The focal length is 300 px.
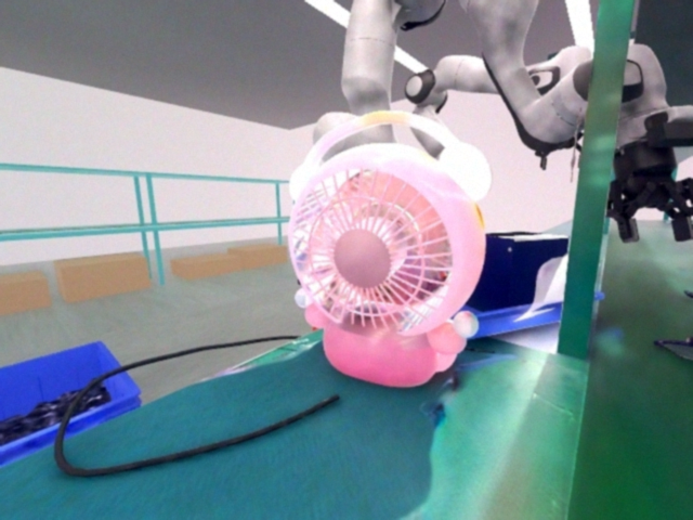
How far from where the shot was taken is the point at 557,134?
1.845 ft

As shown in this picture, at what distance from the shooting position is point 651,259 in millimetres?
1070

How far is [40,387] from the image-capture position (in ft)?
3.545

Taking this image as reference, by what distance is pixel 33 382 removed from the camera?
3.498 feet

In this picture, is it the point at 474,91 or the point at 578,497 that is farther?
the point at 474,91

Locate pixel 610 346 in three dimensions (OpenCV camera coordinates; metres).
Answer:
(0.381, 0.124, 0.435)

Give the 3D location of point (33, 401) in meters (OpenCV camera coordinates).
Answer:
(-1.116, 0.503, 1.071)

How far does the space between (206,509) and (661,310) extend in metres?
0.790

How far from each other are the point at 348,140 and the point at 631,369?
564 millimetres

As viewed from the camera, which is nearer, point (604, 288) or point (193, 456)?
point (193, 456)

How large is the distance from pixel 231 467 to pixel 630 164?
0.700 m

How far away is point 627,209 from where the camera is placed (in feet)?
1.607

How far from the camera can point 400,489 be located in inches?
8.66

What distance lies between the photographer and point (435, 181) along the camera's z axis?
0.274 metres

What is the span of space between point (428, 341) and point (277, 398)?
0.176 metres

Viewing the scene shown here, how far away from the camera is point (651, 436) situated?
268 millimetres

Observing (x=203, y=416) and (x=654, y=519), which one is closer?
(x=654, y=519)

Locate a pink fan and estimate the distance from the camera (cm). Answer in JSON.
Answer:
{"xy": [397, 282], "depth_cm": 39.8}
